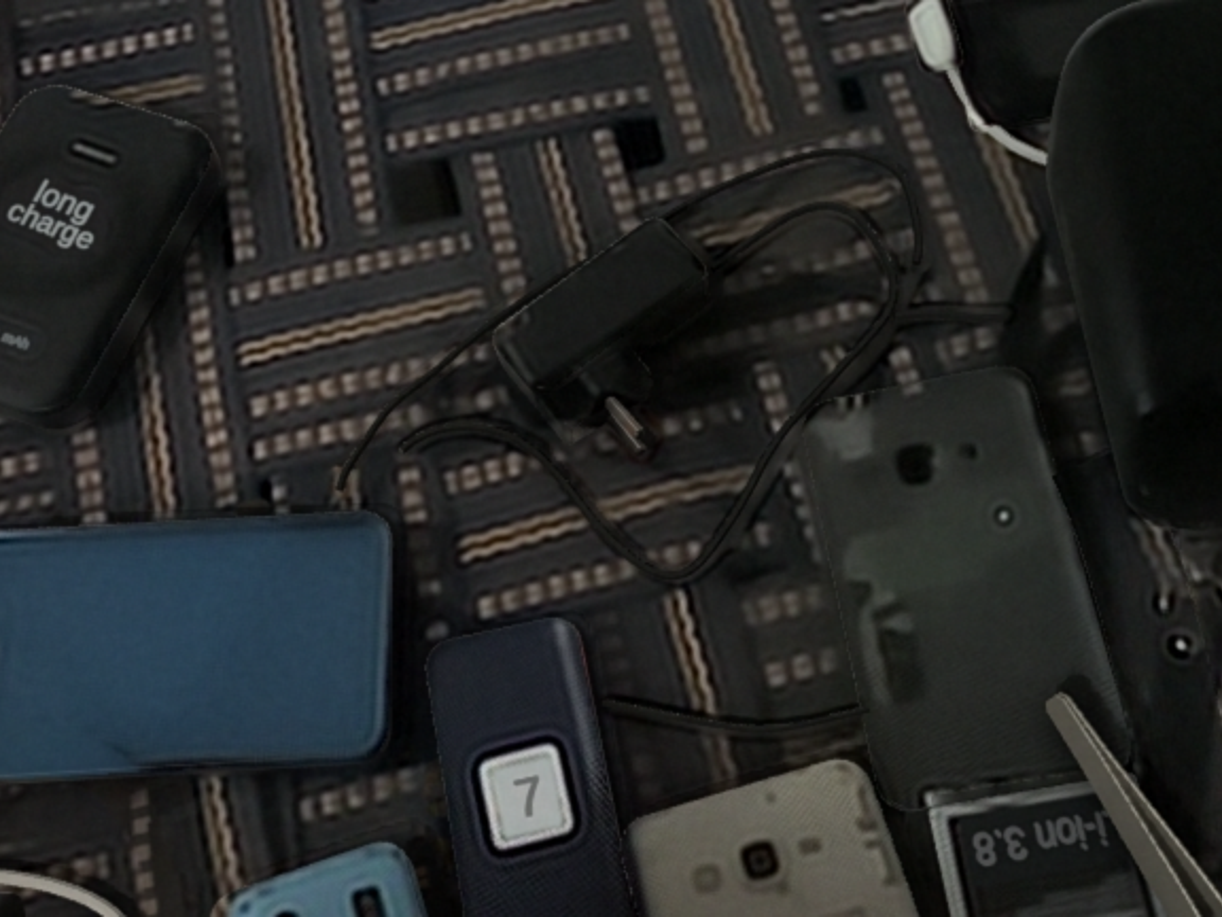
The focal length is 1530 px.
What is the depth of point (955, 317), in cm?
46.3
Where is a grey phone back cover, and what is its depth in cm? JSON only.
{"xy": [987, 574], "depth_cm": 43.2}
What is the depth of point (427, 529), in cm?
46.1
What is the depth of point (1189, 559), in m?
0.429
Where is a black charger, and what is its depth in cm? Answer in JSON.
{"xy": [580, 330], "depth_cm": 45.8}
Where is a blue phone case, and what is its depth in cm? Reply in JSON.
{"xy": [60, 659], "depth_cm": 43.8}
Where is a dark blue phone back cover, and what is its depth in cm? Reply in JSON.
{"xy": [522, 716], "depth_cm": 43.0}
